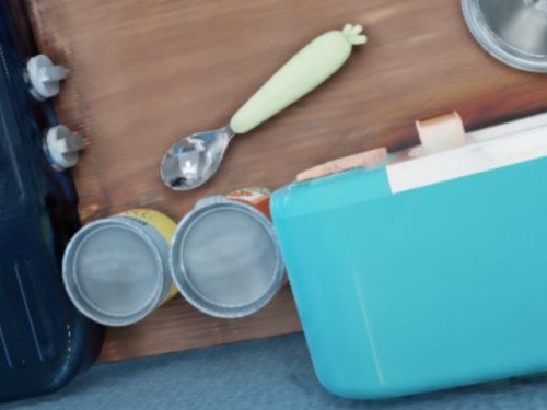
Along the camera's viewing axis, the green handled spoon located at (186,167) is 53 centimeters out.
From the look of it, the stove knob located at (41,65) is 53 centimeters from the camera.
Taking depth into account, the stove knob located at (41,65) and the pineapple can located at (107,276) are 14 centimeters apart.
From the viewpoint of this photo, the teal toy microwave located at (511,211) is 36 centimeters away.
